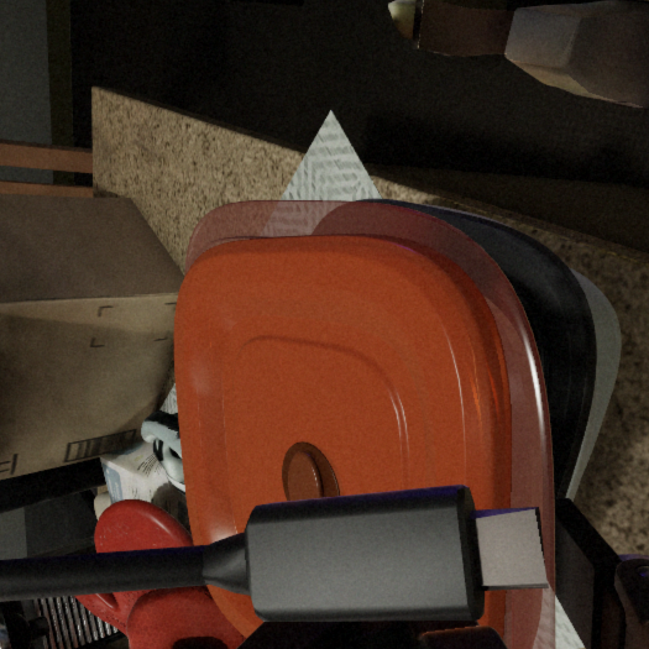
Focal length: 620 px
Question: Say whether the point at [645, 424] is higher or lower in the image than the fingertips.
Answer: higher

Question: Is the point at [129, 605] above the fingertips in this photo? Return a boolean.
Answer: false

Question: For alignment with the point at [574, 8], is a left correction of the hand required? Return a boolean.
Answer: false

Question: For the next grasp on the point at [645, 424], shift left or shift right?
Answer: right

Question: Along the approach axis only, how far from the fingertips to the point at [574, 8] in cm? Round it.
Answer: 14 centimeters

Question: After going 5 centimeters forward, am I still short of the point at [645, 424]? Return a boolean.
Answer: true

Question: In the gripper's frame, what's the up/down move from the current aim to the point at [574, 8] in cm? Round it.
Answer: 17 centimeters up

